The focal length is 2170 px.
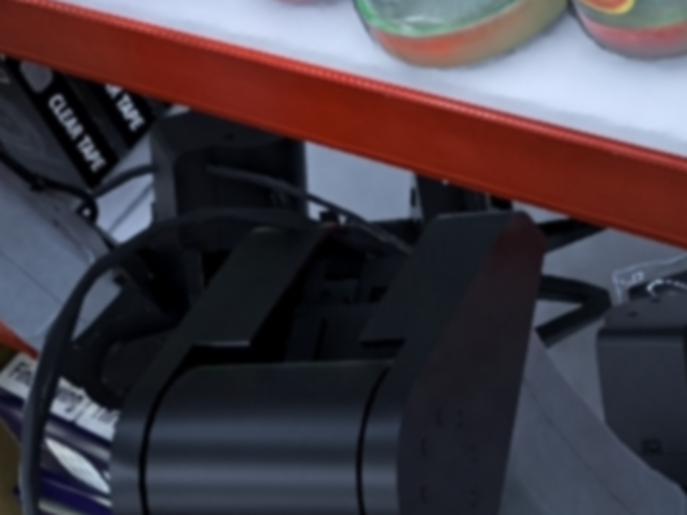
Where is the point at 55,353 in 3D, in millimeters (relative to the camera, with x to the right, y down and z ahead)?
(-80, 27, 604)

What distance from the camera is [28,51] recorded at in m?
1.002

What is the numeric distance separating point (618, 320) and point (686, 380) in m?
0.042

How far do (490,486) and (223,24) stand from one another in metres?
0.355

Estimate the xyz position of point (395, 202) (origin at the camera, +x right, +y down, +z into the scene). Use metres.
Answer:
(0.031, -0.033, 1.302)

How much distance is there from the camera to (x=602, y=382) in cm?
84.2

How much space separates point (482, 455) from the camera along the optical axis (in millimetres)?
604

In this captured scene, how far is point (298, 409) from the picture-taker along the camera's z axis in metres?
0.581

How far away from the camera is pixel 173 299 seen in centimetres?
106.3

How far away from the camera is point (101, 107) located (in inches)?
56.17

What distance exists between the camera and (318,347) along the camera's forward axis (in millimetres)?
654

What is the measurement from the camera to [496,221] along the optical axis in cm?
62.9

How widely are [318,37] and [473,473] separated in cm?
31.7

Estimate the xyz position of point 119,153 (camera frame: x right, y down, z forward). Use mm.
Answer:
(-151, -69, 1454)

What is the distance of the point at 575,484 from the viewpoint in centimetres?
70.9

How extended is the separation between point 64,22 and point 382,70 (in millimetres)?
177
